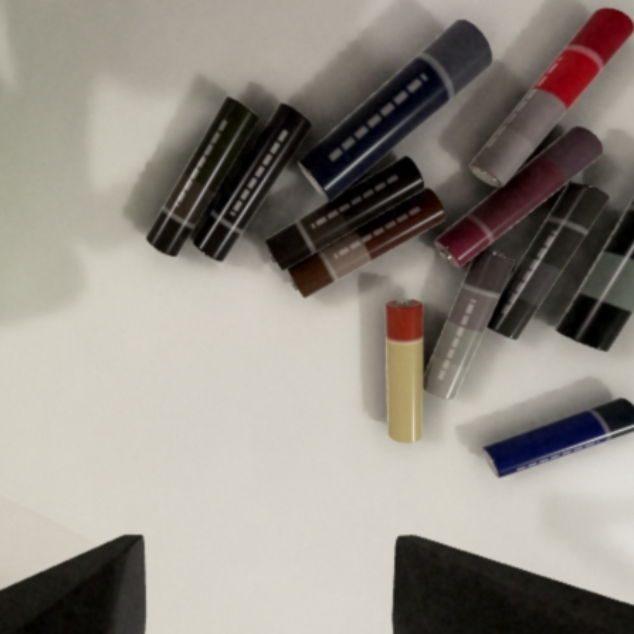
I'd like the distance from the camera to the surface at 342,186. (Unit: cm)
12.7 centimetres

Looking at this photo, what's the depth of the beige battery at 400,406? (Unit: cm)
14.9 centimetres

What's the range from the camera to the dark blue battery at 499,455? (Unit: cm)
16.0 centimetres

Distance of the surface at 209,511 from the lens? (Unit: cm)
16.3 centimetres

